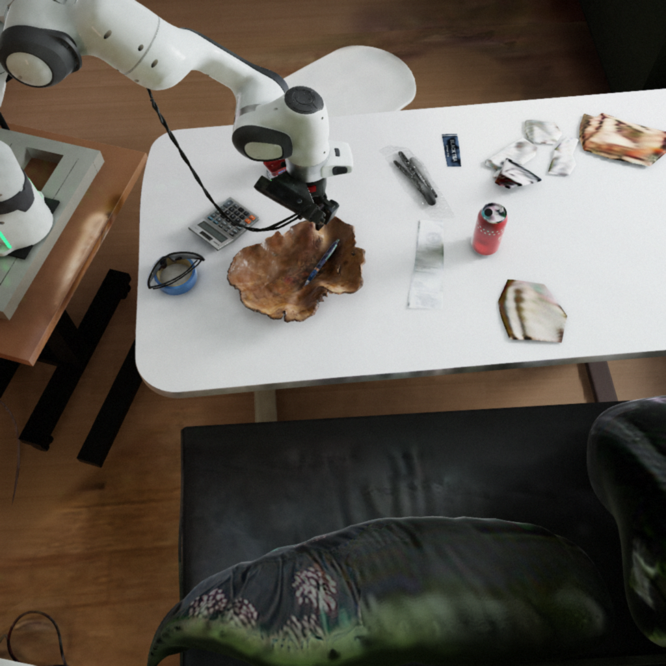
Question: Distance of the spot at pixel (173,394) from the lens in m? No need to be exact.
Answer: 1.5 m

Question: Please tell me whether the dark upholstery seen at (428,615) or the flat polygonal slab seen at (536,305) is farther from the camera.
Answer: The flat polygonal slab

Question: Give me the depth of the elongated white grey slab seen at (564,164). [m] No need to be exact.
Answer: 1.8 m

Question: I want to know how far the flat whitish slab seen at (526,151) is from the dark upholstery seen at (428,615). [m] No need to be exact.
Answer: 1.1 m

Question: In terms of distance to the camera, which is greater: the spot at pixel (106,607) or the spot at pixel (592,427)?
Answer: The spot at pixel (106,607)

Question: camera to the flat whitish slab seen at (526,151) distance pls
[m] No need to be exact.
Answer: 1.8 m

